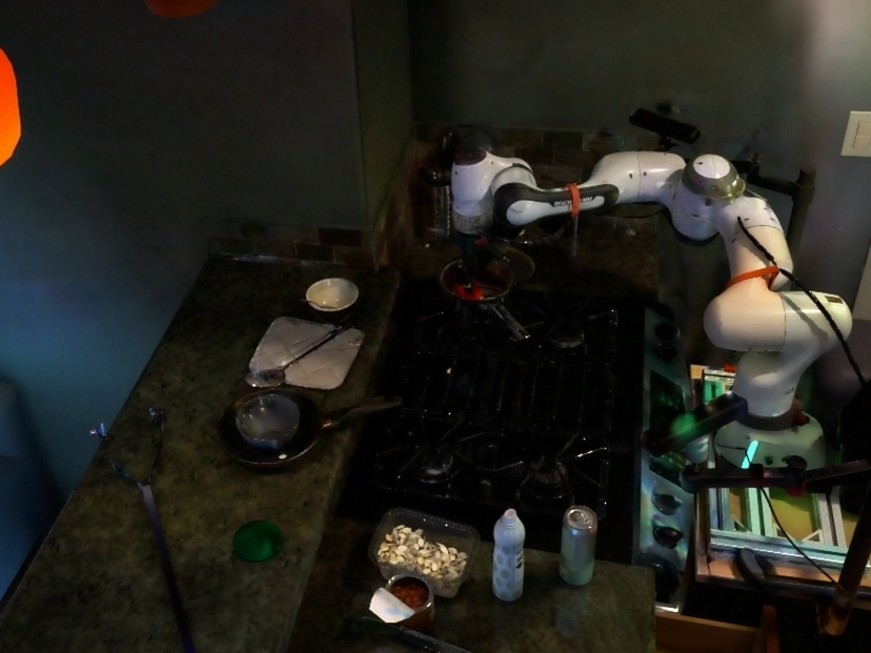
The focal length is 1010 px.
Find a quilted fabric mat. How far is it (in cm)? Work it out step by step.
Pixel: (287, 333)
Opposite edges: (258, 345), (352, 361)
Span in the image = √((352 - 258)² + (361 - 345)²) = 95 px
Real span ≈ 20.8 cm
Depth = focal length × real span / span in the image = 1010 × 20.8 / 95 = 221.1 cm
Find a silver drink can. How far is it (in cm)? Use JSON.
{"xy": [573, 528], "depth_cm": 171.7}
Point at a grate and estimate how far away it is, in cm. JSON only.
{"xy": [545, 301], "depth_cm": 242.3}
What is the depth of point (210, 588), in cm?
166.9
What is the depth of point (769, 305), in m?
1.858
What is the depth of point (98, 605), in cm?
166.3
